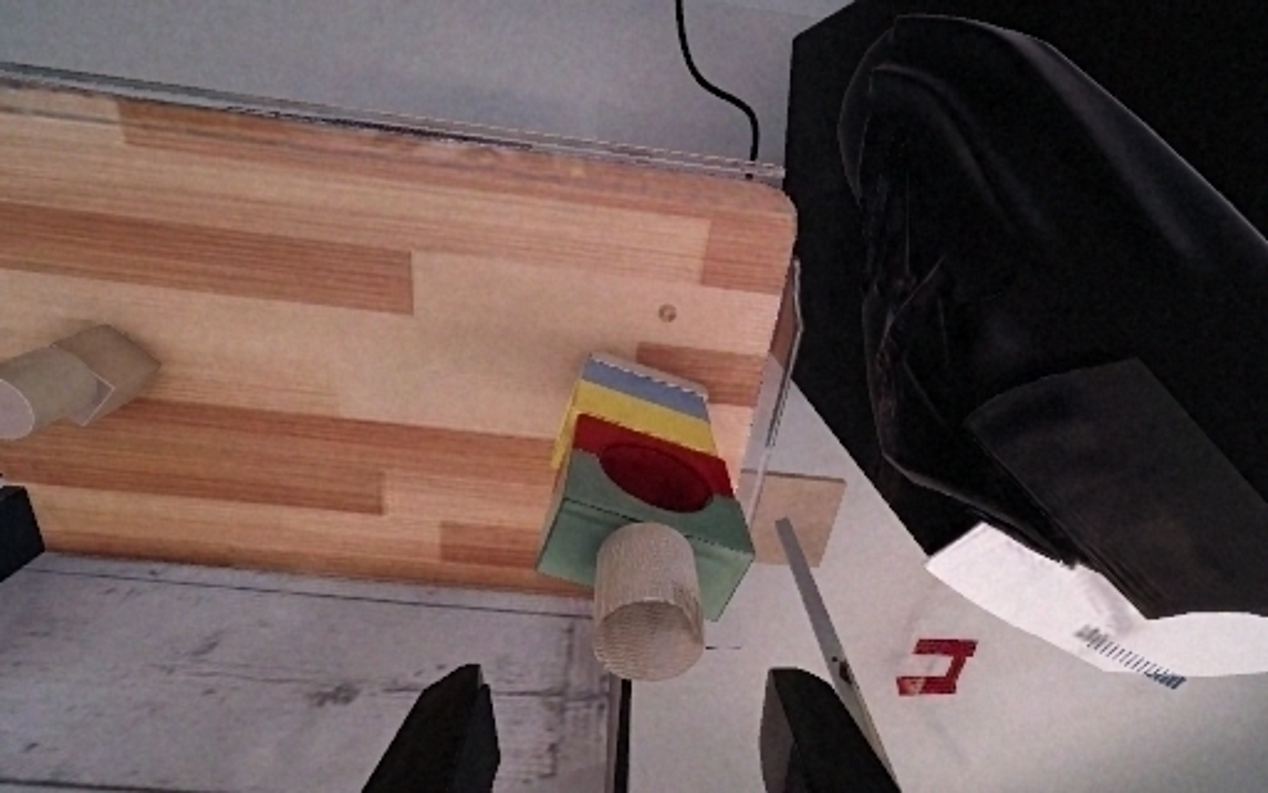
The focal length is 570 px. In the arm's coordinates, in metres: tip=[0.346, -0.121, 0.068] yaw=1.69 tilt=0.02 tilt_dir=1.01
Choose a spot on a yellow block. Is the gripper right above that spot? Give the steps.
Yellow block: at (627, 412)
Where the gripper would land: (628, 519)
Gap right in the image ≈ 0.000 m
Gap up in the image ≈ -0.001 m
Image right, in the arm's axes = (cos(yaw), sin(yaw)) = (cos(1.69), sin(1.69)) = (-0.119, 0.993)
Image up, in the arm's axes = (-sin(yaw), cos(yaw)) = (-0.993, -0.119)
Move = gap right * image right + gap up * image up = 0.000 * (-0.119, 0.993) + (-0.001) * (-0.993, -0.119) = (0.001, 0.000) m
New position = tip + move = (0.346, -0.121) + (0.001, 0.000) = (0.347, -0.121) m
Length of the move = sqrt(0.001^2 + 0.000^2) = 0.001 m
Lined up (within 0.02 m)? 0.001 < 0.02, so yes
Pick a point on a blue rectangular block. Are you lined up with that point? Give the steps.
Blue rectangular block: at (647, 387)
Where the gripper would land: (628, 519)
Gap right in the image ≈ 0.009 m
Gap up in the image ≈ -0.005 m, ignoring height (the point only appears above the landing spot because of the viewpoint)
Image right, in the arm's axes = (cos(yaw), sin(yaw)) = (cos(1.69), sin(1.69)) = (-0.119, 0.993)
Image up, in the arm's axes = (-sin(yaw), cos(yaw)) = (-0.993, -0.119)
Move = gap right * image right + gap up * image up = 0.009 * (-0.119, 0.993) + (-0.005) * (-0.993, -0.119) = (0.004, 0.010) m
New position = tip + move = (0.346, -0.121) + (0.004, 0.010) = (0.350, -0.111) m
Length of the move = sqrt(0.004^2 + 0.010^2) = 0.011 m
Lined up (within 0.02 m)? 0.011 < 0.02, so yes
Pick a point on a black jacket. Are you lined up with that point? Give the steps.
Black jacket: at (1033, 400)
Where the gripper would land: (628, 519)
Gap right in the image ≈ 0.216 m
Gap up in the image ≈ -0.028 m, ignoring height (the point only appears above the landing spot because of the viewpoint)
Image right, in the arm's axes = (cos(yaw), sin(yaw)) = (cos(1.69), sin(1.69)) = (-0.119, 0.993)
Image up, in the arm's axes = (-sin(yaw), cos(yaw)) = (-0.993, -0.119)
Move = gap right * image right + gap up * image up = 0.216 * (-0.119, 0.993) + (-0.028) * (-0.993, -0.119) = (0.002, 0.218) m
New position = tip + move = (0.346, -0.121) + (0.002, 0.218) = (0.348, 0.097) m
Length of the move = sqrt(0.002^2 + 0.218^2) = 0.218 m
Lined up (within 0.02 m)? 0.218 >= 0.02, so no
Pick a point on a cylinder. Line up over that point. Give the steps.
Cylinder: at (625, 638)
Where the gripper would land: (628, 519)
Gap right in the image ≈ -0.001 m
Gap up in the image ≈ -0.013 m
Image right, in the arm's axes = (cos(yaw), sin(yaw)) = (cos(1.69), sin(1.69)) = (-0.119, 0.993)
Image up, in the arm's axes = (-sin(yaw), cos(yaw)) = (-0.993, -0.119)
Move = gap right * image right + gap up * image up = -0.001 * (-0.119, 0.993) + (-0.013) * (-0.993, -0.119) = (0.013, 0.001) m
New position = tip + move = (0.346, -0.121) + (0.013, 0.001) = (0.359, -0.120) m
Length of the move = sqrt(0.013^2 + 0.001^2) = 0.013 m
Already lined up (within 0.02 m)? 0.013 < 0.02, so yes
